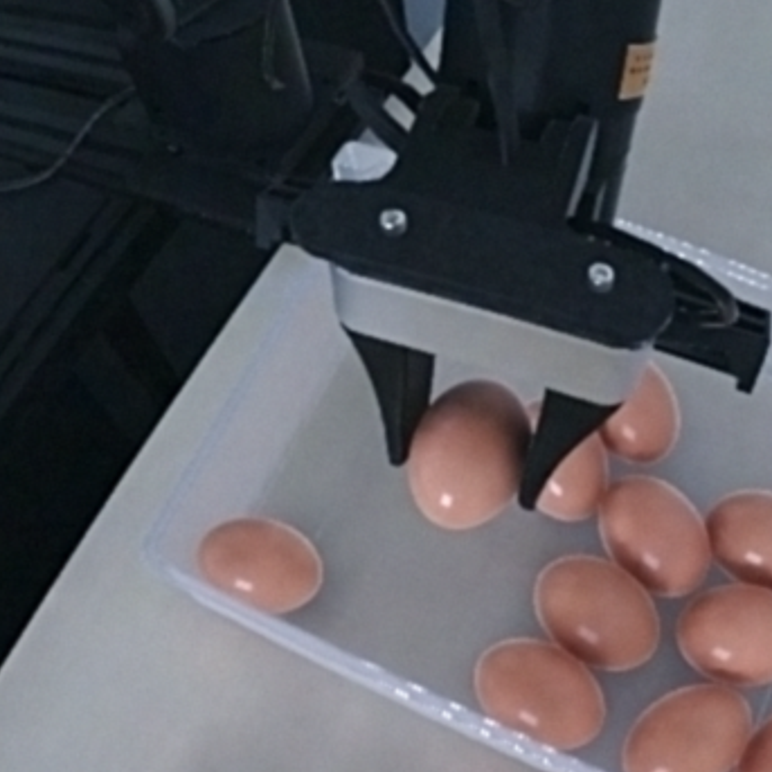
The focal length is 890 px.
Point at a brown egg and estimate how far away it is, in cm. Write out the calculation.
Location: (476, 449)
Edges: (448, 528), (488, 378)
Apparent size = sqrt((488 - 448)**2 + (528 - 378)**2) = 155 px
Actual size ~ 5.5 cm
Depth = focal length * actual size / apparent size = 890 * 5.5 / 155 = 31.6 cm
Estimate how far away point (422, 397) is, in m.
0.31
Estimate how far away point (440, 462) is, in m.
0.29
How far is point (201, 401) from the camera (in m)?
0.47
